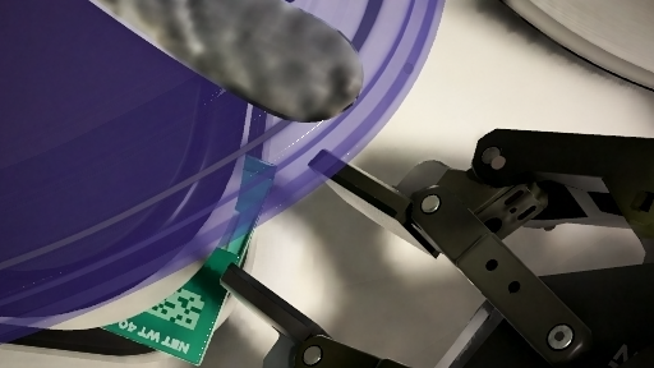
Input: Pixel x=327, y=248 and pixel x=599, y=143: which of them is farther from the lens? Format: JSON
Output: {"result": "pixel x=327, y=248"}
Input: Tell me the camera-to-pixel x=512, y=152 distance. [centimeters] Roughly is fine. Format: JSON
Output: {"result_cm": 45}
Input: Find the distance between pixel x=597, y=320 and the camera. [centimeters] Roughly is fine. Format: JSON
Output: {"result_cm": 42}
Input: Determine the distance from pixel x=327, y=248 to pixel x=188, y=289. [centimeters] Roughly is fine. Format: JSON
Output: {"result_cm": 7}
